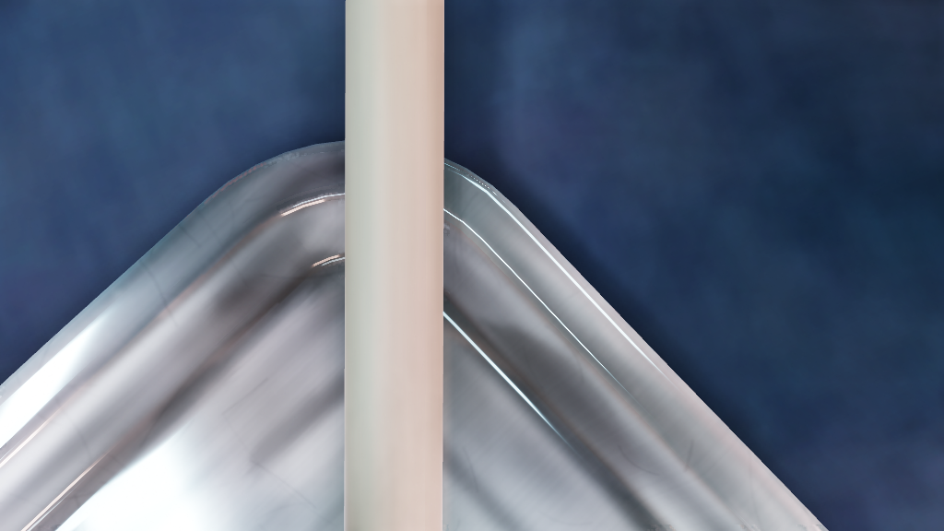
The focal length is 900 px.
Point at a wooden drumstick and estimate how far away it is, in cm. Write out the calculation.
Pixel: (400, 358)
Edges: (344, 265), (443, 265)
Span in the image = 443 - 344 = 99 px
Physical span ~ 1.6 cm
Distance from the camera = focal length * physical span / span in the image = 900 * 1.6 / 99 = 14.5 cm
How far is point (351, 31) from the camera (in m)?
0.15
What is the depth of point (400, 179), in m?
0.14
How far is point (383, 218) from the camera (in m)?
0.14
